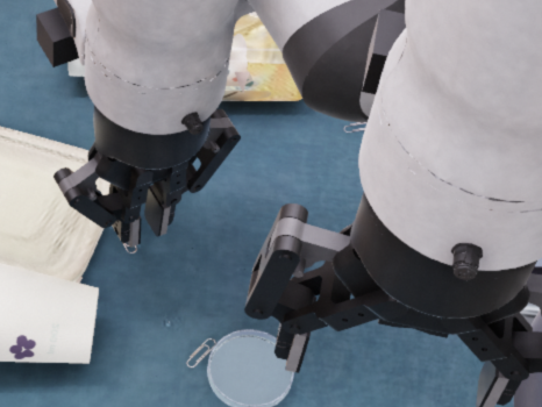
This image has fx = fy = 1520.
distance from the clear round lid at (258, 388) to the spot at (198, 295)? Answer in a sentence.

The segment joining the clear round lid at (258, 388) and the spot at (198, 295) has a length of 0.085 m.

distance from the spot at (18, 69) to the white paper cup at (52, 309)? Answer in a sentence.

The segment joining the spot at (18, 69) and the white paper cup at (52, 309) has a length of 0.256 m.

distance from the spot at (500, 198) to the spot at (119, 394)? Answer in a sentence.

The segment joining the spot at (500, 198) and the spot at (119, 394) has a length of 0.562 m.

distance from the spot at (323, 54) to the spot at (263, 73)? Answer in a sentence.

The segment joining the spot at (323, 54) and the spot at (263, 73) has a length of 0.344 m.

